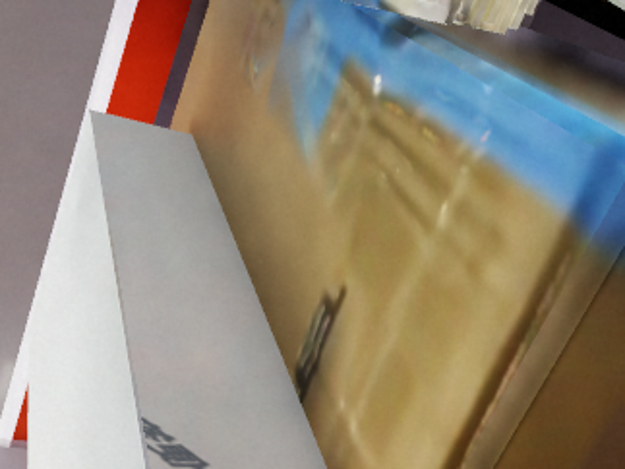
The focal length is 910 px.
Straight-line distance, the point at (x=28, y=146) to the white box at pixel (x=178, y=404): 0.49m.
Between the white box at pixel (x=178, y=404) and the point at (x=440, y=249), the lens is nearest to the point at (x=440, y=249).
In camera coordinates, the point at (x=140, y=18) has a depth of 0.61m.
